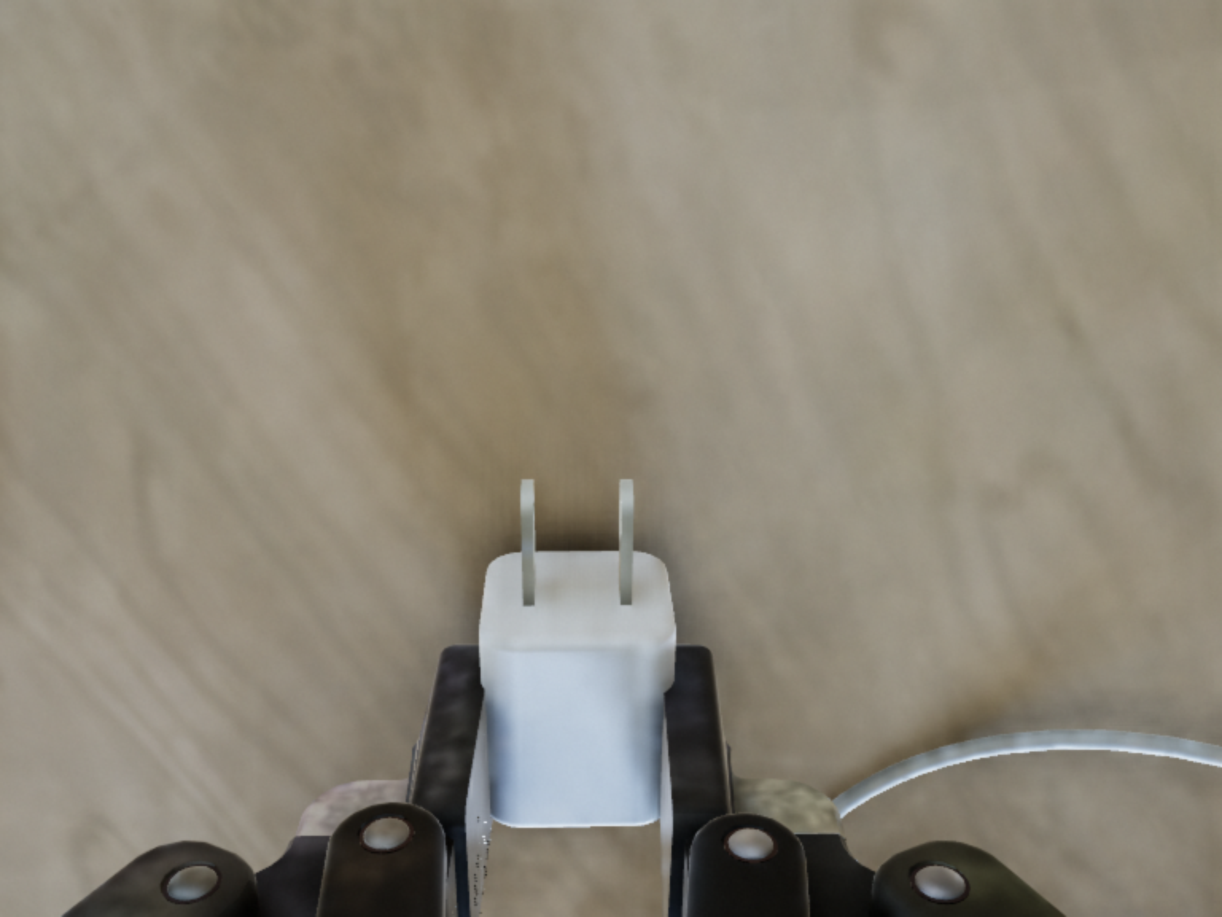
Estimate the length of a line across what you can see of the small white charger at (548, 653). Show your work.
Real size ≈ 2.4 cm
Edges: (480, 653), (674, 653)
Apparent size = 674 − 480 = 194 px
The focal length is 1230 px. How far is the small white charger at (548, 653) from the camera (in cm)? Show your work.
Distance from the camera = focal length × real size / apparent size = 1230 × 2.4 / 194 = 15.2 cm
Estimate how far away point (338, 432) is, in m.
0.172
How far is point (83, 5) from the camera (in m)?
0.151
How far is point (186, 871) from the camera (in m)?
0.120
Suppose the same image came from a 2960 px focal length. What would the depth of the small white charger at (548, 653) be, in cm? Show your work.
Distance from the camera = focal length × real size / apparent size = 2960 × 2.4 / 194 = 36.6 cm
